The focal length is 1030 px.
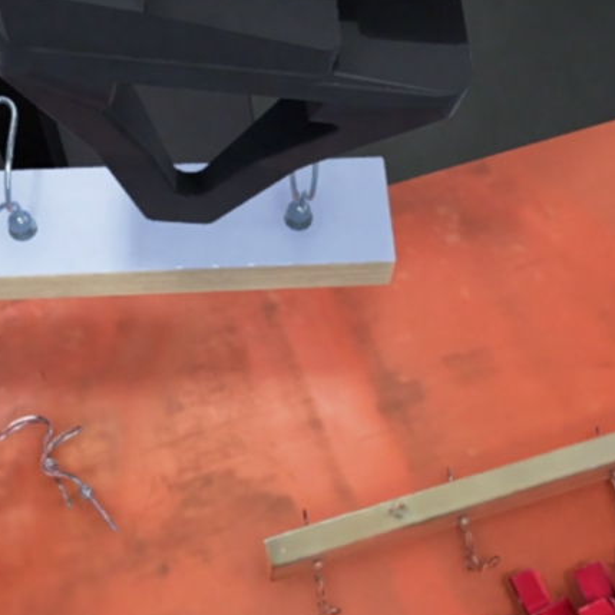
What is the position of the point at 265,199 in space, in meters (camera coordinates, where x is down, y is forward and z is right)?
(-0.030, 0.286, -0.012)

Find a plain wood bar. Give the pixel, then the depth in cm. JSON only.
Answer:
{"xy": [293, 546], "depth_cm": 52.1}

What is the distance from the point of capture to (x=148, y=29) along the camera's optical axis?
0.425ft

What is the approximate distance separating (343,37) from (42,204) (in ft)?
0.519

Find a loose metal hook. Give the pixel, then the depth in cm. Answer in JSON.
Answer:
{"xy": [85, 489], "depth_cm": 55.5}

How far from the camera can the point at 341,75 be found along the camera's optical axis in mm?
141

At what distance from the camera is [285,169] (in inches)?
7.27

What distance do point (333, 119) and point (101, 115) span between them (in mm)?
35

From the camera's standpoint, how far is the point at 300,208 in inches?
10.90

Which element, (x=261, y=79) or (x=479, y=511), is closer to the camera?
(x=261, y=79)

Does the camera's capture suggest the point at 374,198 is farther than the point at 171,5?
Yes

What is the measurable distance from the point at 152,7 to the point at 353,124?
0.037 m

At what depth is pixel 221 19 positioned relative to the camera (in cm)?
13.3

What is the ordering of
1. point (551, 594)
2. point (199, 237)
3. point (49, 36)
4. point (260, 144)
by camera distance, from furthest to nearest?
point (551, 594)
point (199, 237)
point (260, 144)
point (49, 36)

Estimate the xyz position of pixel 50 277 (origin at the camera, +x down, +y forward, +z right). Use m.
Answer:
(-0.008, 0.275, -0.069)

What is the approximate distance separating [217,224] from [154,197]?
0.086m

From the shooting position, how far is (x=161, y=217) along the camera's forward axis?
0.676ft

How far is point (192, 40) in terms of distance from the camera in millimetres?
132

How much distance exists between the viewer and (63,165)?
3.870 feet
